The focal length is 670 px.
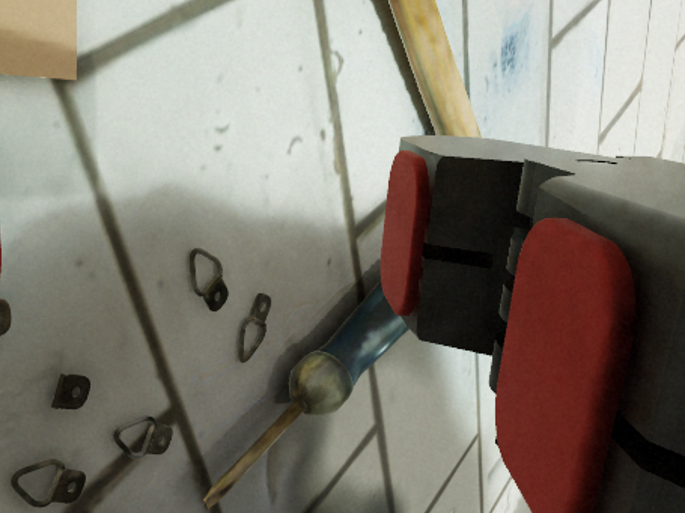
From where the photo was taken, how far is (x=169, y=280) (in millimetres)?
240

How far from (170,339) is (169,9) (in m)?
0.116

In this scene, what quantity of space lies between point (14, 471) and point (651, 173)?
18.8cm

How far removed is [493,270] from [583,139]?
0.544 meters

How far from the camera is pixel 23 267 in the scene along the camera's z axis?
7.31 inches

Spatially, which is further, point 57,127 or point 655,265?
point 57,127

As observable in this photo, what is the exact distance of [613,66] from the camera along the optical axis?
67.2cm

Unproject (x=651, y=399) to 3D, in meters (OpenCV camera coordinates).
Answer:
(0.027, 0.013, 0.069)

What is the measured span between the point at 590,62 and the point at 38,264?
53.5cm

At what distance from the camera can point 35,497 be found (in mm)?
204

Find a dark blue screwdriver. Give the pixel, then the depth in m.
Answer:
(357, 346), 0.325 m

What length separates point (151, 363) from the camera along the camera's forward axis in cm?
23.9

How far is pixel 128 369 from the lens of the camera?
0.230m

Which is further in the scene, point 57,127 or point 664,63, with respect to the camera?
point 664,63

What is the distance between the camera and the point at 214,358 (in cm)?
27.0

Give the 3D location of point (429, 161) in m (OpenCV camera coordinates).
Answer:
(0.016, -0.019, 0.141)

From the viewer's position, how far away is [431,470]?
50.3 cm

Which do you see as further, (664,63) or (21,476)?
(664,63)
